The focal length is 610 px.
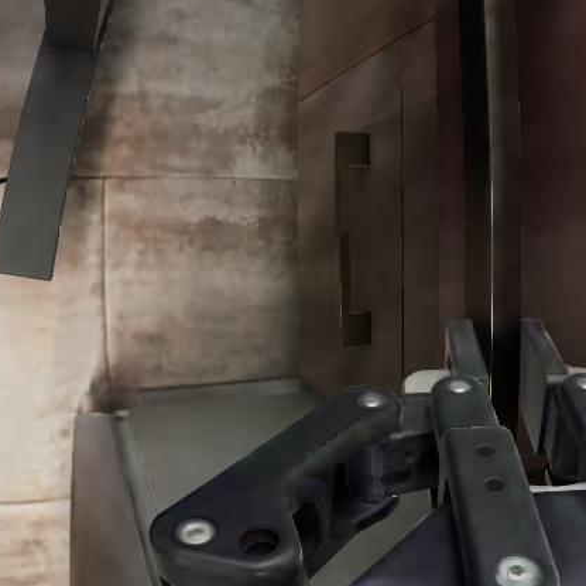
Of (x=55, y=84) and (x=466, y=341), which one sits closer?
(x=466, y=341)

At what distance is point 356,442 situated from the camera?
0.360 feet

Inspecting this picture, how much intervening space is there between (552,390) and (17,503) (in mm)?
870

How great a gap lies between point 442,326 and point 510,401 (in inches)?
3.22

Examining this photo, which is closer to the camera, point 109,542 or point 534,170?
point 534,170

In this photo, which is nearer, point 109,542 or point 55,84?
point 109,542

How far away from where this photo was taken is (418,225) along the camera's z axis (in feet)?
1.744

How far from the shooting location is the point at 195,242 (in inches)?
34.43

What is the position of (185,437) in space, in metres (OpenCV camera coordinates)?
(-0.121, 0.159, 0.661)

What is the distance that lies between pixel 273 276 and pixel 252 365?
0.137 m

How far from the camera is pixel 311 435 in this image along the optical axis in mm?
108

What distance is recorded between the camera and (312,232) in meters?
0.777

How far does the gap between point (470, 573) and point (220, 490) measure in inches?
1.66

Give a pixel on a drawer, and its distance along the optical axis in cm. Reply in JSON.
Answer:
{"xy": [338, 339], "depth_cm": 62.3}

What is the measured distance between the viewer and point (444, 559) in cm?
7.9

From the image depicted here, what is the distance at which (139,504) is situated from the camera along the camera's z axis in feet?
1.583

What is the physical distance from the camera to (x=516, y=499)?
0.081 metres

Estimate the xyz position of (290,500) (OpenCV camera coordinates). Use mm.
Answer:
(-1, 34, 96)
